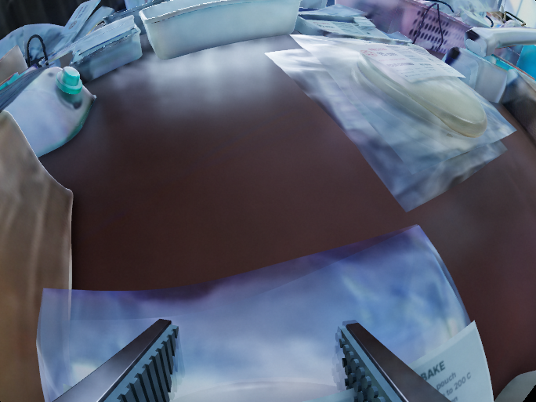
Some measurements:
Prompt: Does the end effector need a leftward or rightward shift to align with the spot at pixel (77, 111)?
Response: Left.

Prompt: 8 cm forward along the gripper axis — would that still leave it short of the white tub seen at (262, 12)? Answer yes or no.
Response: Yes.

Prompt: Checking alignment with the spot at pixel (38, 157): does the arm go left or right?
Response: Left.

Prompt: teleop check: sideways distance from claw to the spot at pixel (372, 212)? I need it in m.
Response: Right by 0.058 m.

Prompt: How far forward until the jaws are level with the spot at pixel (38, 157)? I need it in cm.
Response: 6.6 cm.

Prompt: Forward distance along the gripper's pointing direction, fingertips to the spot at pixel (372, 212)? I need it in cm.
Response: 3.9 cm.

